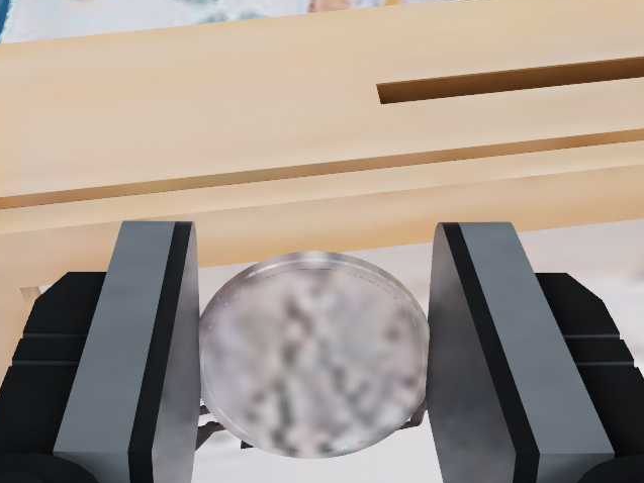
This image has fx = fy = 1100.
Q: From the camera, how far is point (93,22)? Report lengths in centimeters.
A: 50.3 centimeters
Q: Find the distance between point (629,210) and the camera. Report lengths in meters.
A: 0.169 meters
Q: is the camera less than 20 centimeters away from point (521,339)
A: Yes
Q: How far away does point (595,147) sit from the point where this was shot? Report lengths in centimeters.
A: 16.2 centimeters
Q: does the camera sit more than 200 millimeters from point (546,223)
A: No
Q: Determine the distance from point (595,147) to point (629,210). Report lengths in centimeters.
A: 1.3 centimeters
